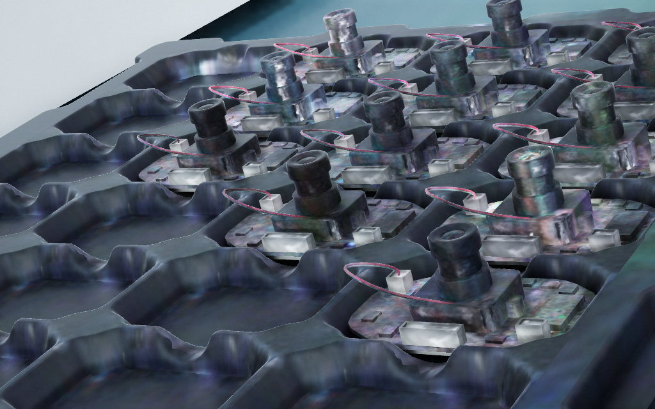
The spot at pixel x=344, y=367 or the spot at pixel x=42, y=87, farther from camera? Comparing the spot at pixel x=344, y=367 with the spot at pixel x=42, y=87, the object at greater depth is the spot at pixel x=42, y=87.
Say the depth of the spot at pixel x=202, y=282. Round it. The camera is separated from the spot at pixel x=202, y=282 by 48 cm.
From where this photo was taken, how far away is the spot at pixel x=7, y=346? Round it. From where the picture was taken, the spot at pixel x=7, y=346 is about 47 cm away.
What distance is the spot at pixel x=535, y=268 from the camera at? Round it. The z-distance from the camera to the spot at pixel x=535, y=268 is 42 cm.
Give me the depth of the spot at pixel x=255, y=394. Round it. Looking through the camera, the spot at pixel x=255, y=394 is about 39 cm away.
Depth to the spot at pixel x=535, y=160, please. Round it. The spot at pixel x=535, y=160 sits 43 cm from the camera.
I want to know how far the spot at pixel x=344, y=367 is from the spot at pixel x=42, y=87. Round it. The estimated distance from the spot at pixel x=42, y=87 to the spot at pixel x=344, y=367 is 36 cm.
